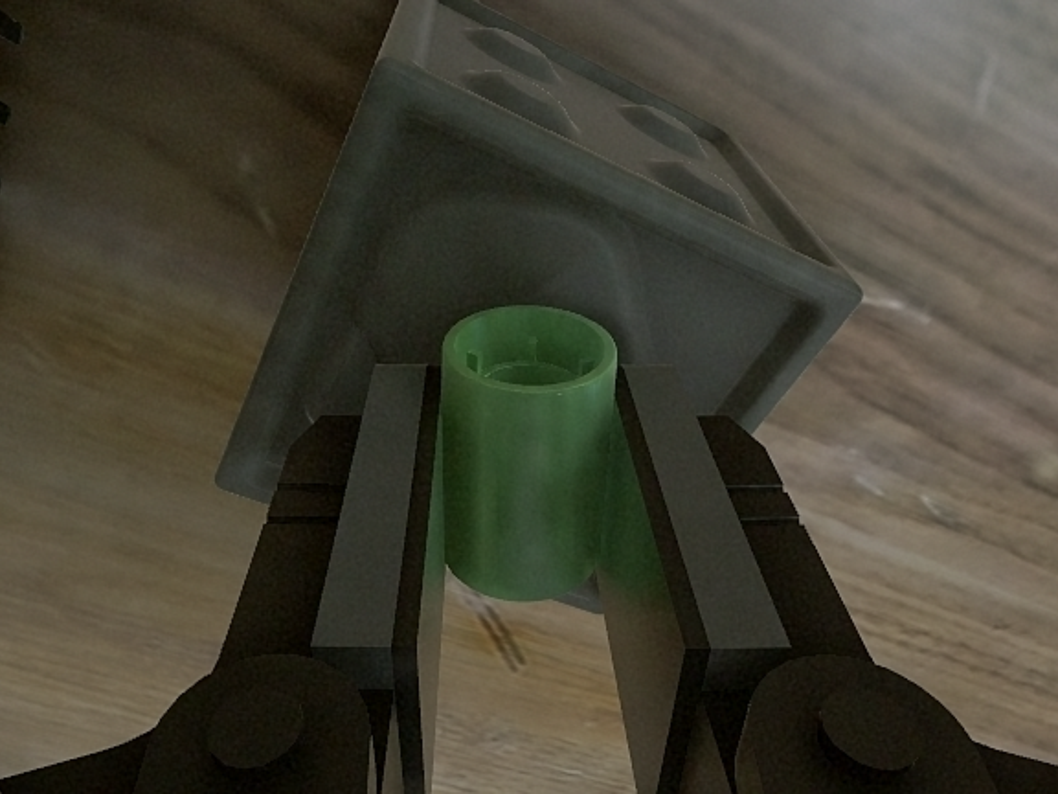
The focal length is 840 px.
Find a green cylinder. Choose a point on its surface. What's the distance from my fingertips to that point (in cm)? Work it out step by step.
Where the fingertips would meet: pixel (522, 482), depth ≈ 8.3 cm
Green cylinder: pixel (504, 399), depth ≈ 7.0 cm
Forward = object depth − fingertip depth = 7.0 − 8.3 = -1.3 cm
Right of the fingertips ≈ -0.2 cm
Down from the fingertips ≈ -0.8 cm
Straight-line distance = √(forward² + right² + down²) = √((-1.3)² + (-0.2)² + (-0.8)²) = 1.5 cm
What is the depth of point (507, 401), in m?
0.070
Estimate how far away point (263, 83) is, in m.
0.124
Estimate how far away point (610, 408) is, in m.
0.075
